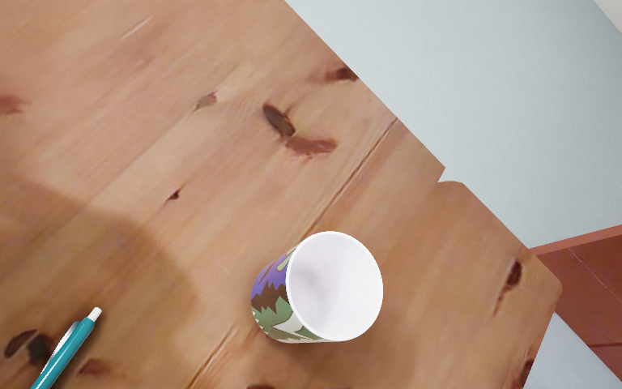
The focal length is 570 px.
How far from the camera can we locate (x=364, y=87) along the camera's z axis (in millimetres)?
622

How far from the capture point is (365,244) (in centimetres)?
56.4

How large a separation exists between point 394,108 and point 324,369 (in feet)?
3.973

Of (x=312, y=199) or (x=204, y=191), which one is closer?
(x=204, y=191)

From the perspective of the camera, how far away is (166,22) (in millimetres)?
535

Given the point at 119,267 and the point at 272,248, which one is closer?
the point at 119,267

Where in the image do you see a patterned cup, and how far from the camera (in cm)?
[308,305], 51.0 cm

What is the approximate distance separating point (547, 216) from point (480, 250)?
1.281 metres

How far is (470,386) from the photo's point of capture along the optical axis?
57.2 centimetres

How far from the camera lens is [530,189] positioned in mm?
1782

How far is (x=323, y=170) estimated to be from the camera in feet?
1.859

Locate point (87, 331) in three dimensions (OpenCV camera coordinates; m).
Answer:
(-0.166, 0.101, 0.420)

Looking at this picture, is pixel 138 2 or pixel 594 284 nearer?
pixel 138 2

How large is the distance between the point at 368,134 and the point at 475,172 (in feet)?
3.850

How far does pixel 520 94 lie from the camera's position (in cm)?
189.4

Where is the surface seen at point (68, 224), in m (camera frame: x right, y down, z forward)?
(-0.191, 0.024, 0.445)

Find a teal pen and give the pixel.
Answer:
(48, 378)

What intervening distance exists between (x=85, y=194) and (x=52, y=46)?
0.132 meters

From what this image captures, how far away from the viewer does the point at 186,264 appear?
1.567 ft
